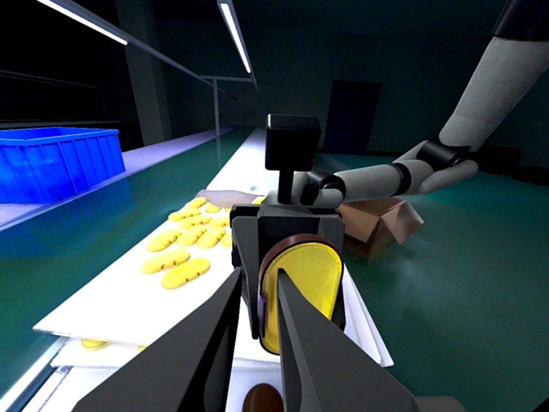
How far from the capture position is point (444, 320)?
1.214m

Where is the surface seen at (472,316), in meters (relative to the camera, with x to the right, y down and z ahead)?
(1.221, 0.684, 1.248)

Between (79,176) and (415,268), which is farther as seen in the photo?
(415,268)

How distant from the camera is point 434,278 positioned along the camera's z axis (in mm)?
1541

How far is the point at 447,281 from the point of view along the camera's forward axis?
1517 millimetres

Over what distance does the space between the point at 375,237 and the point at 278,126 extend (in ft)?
5.393

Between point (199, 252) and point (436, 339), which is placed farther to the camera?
point (436, 339)

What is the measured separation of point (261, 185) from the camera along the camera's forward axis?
89.3 centimetres

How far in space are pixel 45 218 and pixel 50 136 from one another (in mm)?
565

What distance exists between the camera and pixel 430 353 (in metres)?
1.034

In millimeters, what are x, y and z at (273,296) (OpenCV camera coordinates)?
(-1, 52, 116)

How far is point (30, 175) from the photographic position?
58.2cm

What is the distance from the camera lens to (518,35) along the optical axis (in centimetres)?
26.3

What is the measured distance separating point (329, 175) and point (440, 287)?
173.6cm

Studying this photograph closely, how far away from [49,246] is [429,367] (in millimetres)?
1515

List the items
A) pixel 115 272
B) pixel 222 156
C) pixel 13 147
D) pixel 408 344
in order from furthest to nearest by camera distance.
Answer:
pixel 222 156, pixel 408 344, pixel 13 147, pixel 115 272

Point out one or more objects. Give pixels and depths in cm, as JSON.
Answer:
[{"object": "plastic sheet", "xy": [229, 198], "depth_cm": 63.1}]

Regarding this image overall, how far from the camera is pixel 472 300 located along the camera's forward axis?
4.490 ft
